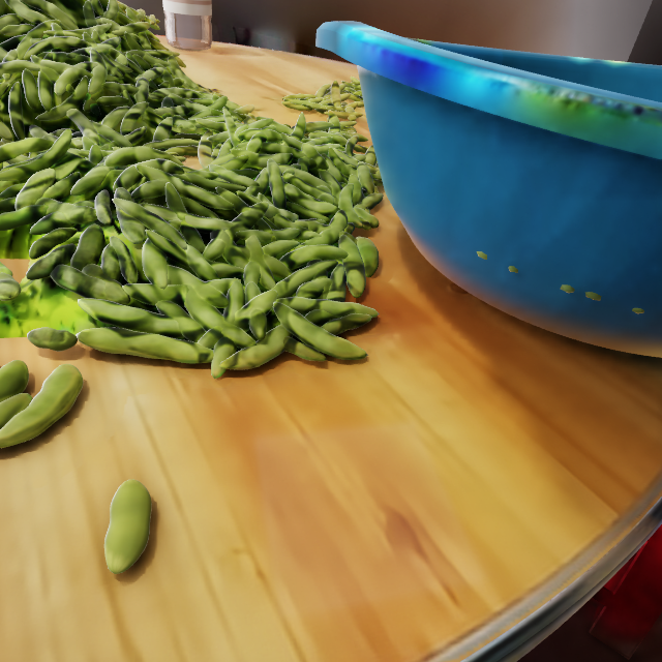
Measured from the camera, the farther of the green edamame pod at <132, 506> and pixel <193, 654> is the green edamame pod at <132, 506>.
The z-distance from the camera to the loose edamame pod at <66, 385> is 20.1 cm.
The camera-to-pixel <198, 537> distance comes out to 16.3 cm.
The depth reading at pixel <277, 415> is 21.0 cm.
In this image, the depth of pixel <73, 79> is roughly 42.6 cm.
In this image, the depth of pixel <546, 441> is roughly 21.6 cm.
